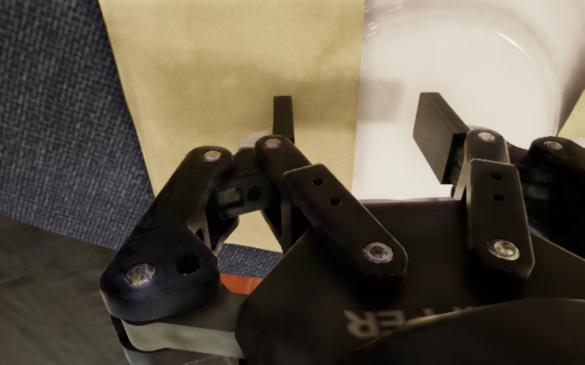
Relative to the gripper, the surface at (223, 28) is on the left.
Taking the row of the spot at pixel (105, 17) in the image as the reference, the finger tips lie below it.
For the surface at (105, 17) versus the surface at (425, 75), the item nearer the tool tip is the surface at (425, 75).
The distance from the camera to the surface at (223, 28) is 16.2cm.
